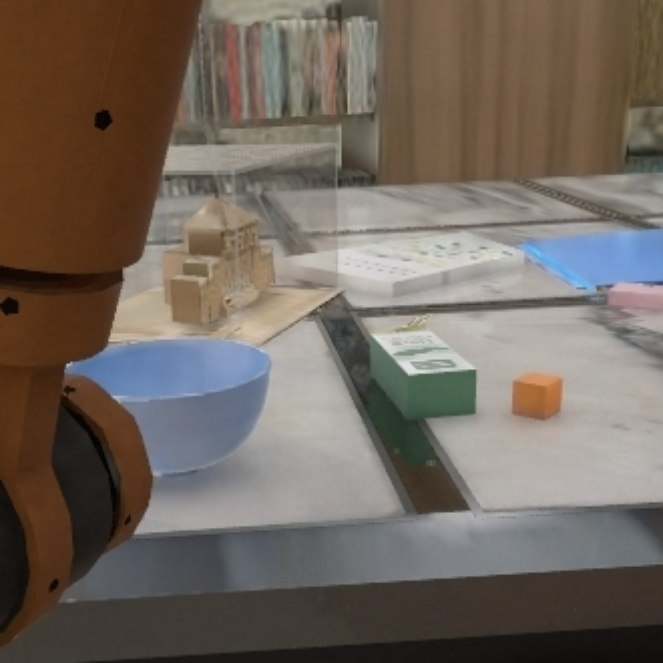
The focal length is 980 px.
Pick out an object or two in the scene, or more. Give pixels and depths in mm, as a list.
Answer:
- pink block [645, 292]: 1127 mm
- white book [424, 256]: 1373 mm
- orange block [547, 390]: 783 mm
- green white box [430, 362]: 816 mm
- blue folder [599, 268]: 1314 mm

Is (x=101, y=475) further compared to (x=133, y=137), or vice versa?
(x=101, y=475)

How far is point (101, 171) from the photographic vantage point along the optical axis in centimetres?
24.6

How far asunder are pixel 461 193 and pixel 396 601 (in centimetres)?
168.7

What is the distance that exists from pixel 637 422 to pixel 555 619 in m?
0.262

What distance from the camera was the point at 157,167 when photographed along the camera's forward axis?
26.8 centimetres

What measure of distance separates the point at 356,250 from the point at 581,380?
59.8 centimetres

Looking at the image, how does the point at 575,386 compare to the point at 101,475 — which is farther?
the point at 575,386

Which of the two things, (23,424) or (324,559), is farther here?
(324,559)

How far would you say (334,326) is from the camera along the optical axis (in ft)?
3.593

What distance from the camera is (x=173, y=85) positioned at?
25.8 cm

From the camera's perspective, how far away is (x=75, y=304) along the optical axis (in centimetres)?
26.4

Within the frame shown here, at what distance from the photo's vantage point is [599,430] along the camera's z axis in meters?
0.766

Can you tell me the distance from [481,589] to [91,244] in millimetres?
372

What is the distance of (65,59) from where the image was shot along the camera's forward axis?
0.229 m

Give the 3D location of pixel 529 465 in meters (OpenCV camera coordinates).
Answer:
(0.138, 0.095, 0.702)

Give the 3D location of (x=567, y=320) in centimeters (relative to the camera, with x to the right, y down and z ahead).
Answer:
(25.2, -1.0, 109.4)

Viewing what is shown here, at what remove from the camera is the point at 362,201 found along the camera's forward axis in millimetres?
2090
